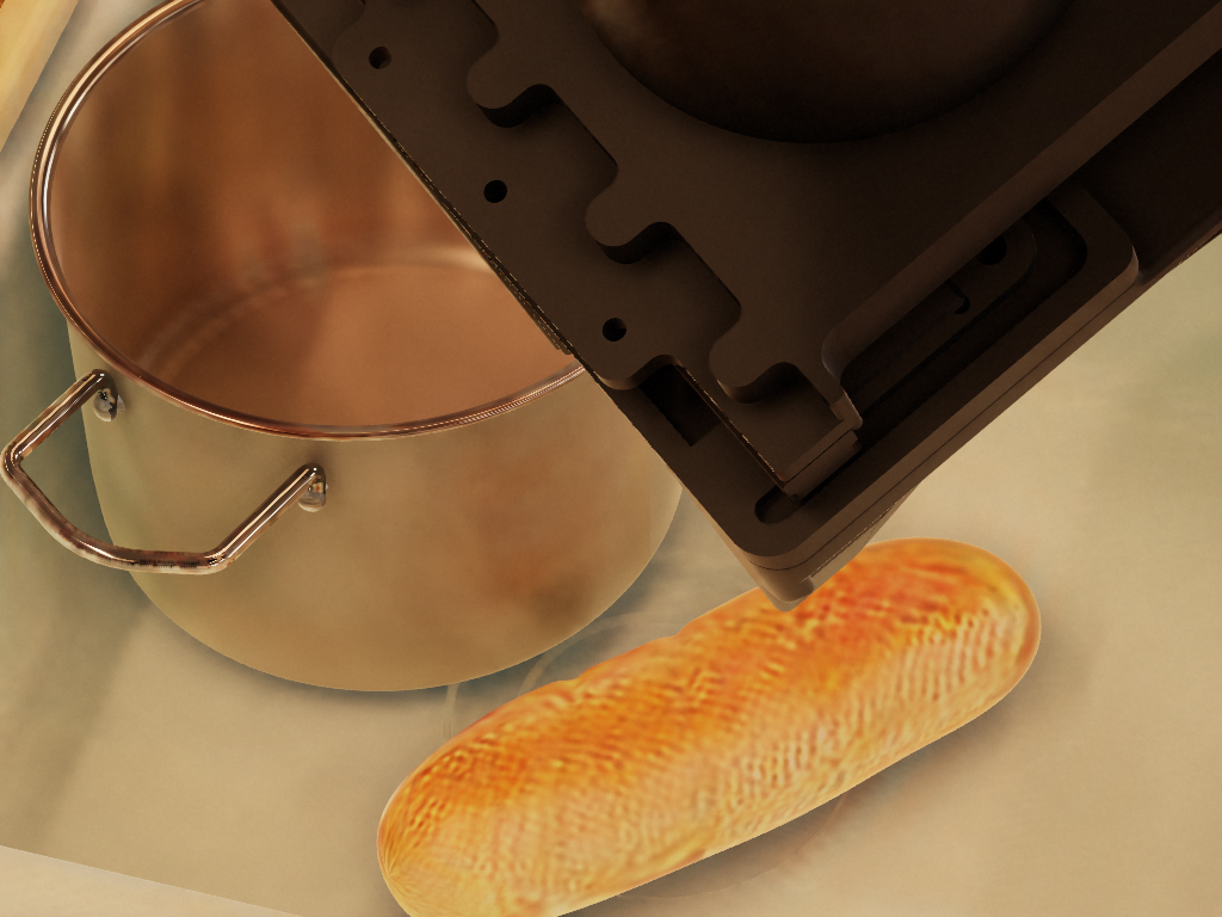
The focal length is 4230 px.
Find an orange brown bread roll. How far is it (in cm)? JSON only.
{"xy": [883, 652], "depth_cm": 59.8}
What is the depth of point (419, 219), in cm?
67.7
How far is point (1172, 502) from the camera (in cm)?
64.9
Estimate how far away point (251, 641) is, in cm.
62.0
